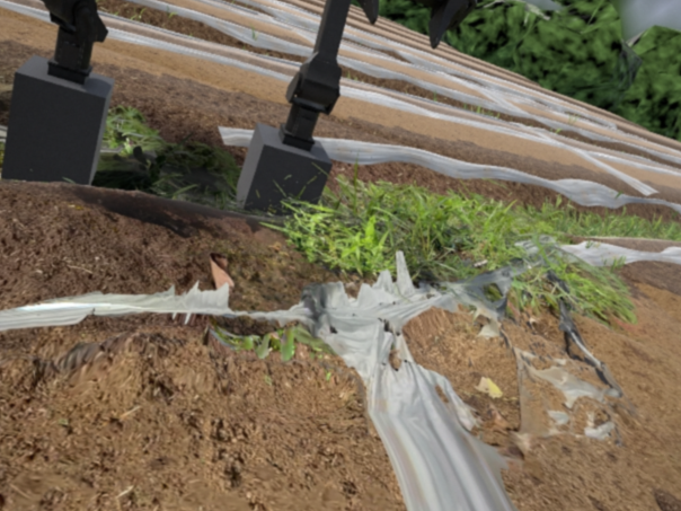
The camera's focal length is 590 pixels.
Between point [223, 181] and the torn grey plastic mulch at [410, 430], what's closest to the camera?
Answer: The torn grey plastic mulch at [410, 430]
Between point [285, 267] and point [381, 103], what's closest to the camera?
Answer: Point [285, 267]
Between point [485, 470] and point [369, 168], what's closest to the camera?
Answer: Point [485, 470]
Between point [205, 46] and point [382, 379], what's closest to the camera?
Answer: Point [382, 379]
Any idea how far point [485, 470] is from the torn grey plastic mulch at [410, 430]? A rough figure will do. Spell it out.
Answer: Eight centimetres
